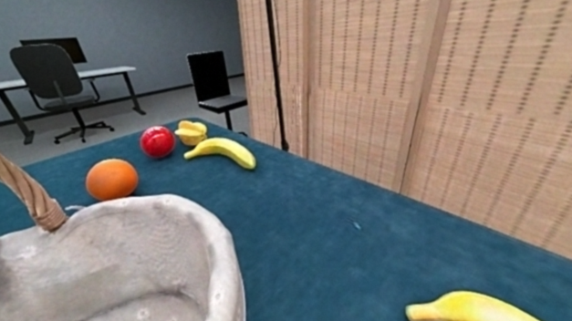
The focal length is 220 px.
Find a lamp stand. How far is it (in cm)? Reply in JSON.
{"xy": [283, 138], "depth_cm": 92.5}
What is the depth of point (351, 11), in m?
0.854
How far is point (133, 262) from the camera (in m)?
0.204
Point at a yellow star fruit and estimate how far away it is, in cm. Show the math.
Position in the image: (192, 136)
Edges: (175, 133), (204, 133)
Size in the image = 204 - 175 = 29 px
Actual size ≈ 8.0 cm
Depth = focal length * actual size / size in the image = 220 * 8.0 / 29 = 60.7 cm
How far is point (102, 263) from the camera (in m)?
0.191
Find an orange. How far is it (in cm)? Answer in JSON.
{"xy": [115, 173], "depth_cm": 39.2}
